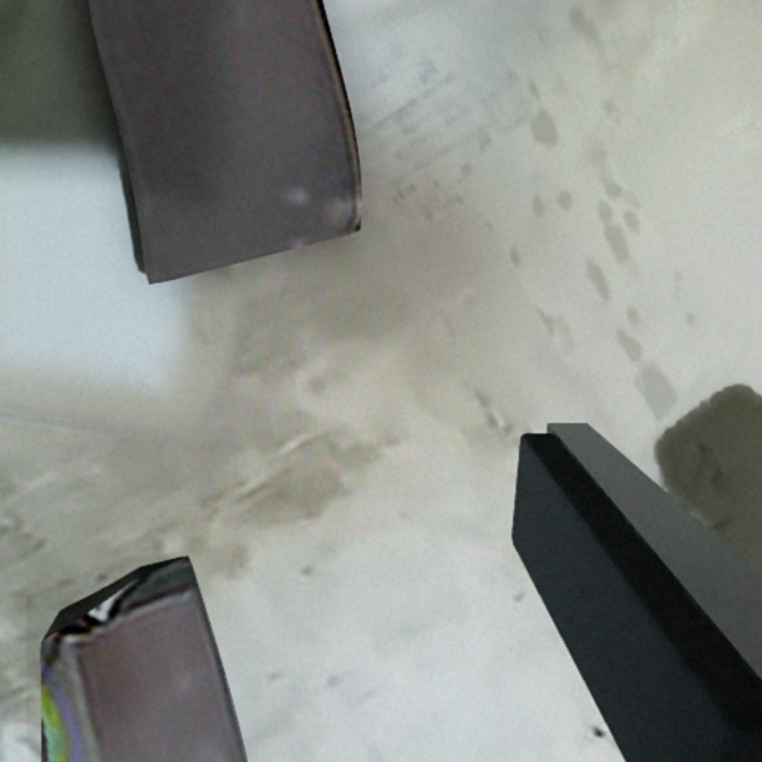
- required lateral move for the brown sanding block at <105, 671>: left
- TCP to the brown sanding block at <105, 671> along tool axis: 9.6 centimetres
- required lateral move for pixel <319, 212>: right
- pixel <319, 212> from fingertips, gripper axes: right: 1.1 centimetres, then up: 1.6 centimetres, then forward: 11.2 centimetres
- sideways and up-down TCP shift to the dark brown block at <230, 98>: left: 0.8 centimetres, then up: 4.0 centimetres
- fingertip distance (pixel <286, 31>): 12.7 centimetres
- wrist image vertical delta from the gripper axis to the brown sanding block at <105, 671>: down: 9.0 centimetres
